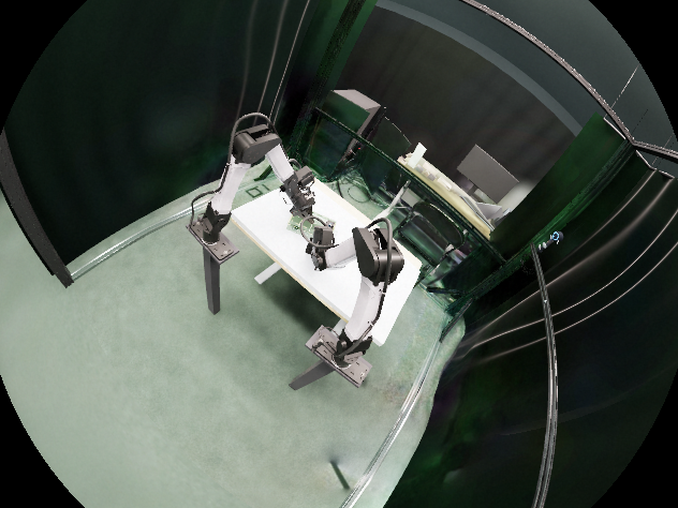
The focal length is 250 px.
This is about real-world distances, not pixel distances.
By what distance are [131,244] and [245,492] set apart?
161.4cm

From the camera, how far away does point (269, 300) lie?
57.81 inches

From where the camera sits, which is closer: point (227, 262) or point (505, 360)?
point (505, 360)

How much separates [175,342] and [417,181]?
1.86m

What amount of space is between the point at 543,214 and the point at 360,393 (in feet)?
5.71

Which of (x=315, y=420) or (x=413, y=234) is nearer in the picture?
(x=315, y=420)

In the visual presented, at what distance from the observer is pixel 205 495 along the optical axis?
0.63m

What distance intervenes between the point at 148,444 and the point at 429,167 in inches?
107.05

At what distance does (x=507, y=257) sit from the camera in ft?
5.43

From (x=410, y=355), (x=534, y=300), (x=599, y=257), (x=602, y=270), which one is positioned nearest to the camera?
(x=602, y=270)

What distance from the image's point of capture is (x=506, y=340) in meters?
1.17

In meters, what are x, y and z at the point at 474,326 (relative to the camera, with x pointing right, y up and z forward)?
(1.162, -0.618, 1.832)

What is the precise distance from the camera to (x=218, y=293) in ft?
3.68

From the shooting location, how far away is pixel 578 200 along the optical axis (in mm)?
1005

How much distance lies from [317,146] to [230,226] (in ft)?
4.02

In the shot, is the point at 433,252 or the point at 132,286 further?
the point at 433,252

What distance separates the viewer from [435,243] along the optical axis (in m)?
1.84

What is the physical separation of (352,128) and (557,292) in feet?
6.67

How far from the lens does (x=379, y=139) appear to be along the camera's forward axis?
248.5cm

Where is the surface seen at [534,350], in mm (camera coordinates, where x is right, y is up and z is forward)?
(994, -491, 907)

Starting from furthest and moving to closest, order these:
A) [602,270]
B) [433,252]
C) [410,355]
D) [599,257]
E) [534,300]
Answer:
1. [433,252]
2. [410,355]
3. [534,300]
4. [599,257]
5. [602,270]

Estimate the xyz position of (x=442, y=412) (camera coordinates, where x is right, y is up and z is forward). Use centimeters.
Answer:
(64.3, -97.9, 121.8)

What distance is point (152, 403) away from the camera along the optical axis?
0.81 m
